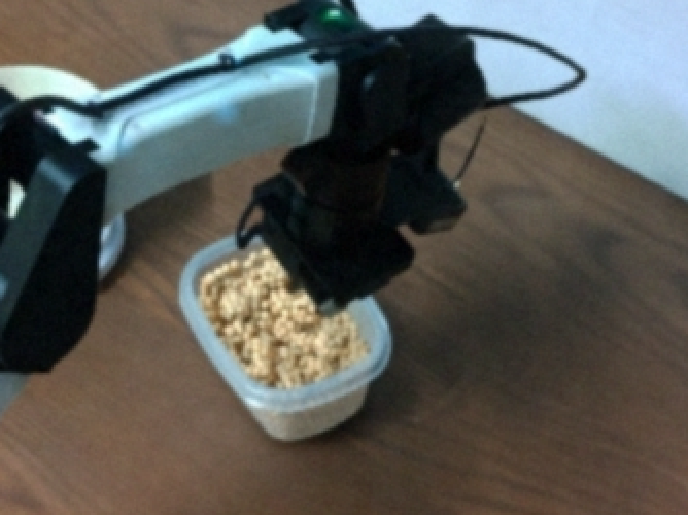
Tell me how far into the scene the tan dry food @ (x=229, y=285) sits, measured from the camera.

About 1.43 meters

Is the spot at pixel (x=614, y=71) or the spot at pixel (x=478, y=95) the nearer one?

The spot at pixel (x=478, y=95)

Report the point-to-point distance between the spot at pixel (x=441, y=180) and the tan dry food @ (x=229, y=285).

About 0.19 meters

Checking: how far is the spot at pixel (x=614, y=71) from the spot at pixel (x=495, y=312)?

About 0.21 meters

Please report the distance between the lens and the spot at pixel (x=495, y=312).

About 1.47 meters

